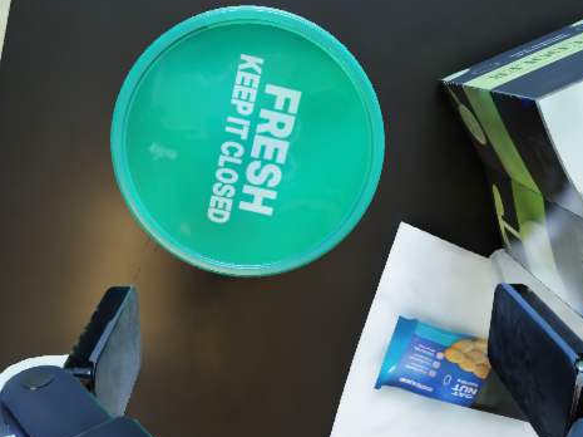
What's the range from the camera to the point at (102,191) in centimeters?
Answer:
31.3 centimeters
distance camera the point at (524,141)
Give it in centimeters.
Answer:
22.9 centimeters
Depth-wise, which is further back, the point at (134,207) or the point at (147,32)?
Answer:
the point at (147,32)
distance from camera to the point at (443,377) in centimeters?
Answer:
33.8 centimeters
Please report the distance between the lens and the point at (355,416). Give it in centimeters.
Answer:
36.5 centimeters
